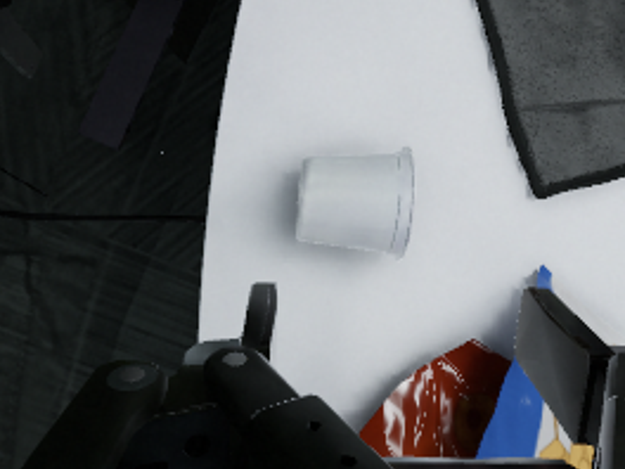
Looking at this photo, what's the depth of the small white cup near (370, 195)? No need to be exact. Spell it out.
twenty-five centimetres
closest to cam between the spot at (98, 401) and the spot at (346, 394)?
the spot at (98, 401)
Verify: the spot at (507, 72) has smaller depth from the camera than the spot at (121, 65). Answer yes or no.
yes
How far from the camera would you say the spot at (330, 287) is? No need to be exact. Spell it out.
twenty-nine centimetres
Is the spot at (214, 304) less than 13 centimetres away from where the picture was taken? Answer yes or no.
no
How far away from the viewer does the spot at (349, 325) sit? No need to be exact. Spell it out.
twenty-nine centimetres
How far would I have to move to get from the spot at (121, 65) to the spot at (507, 72) in a straight line? No need to be exact. Spell it out.
seventy-four centimetres
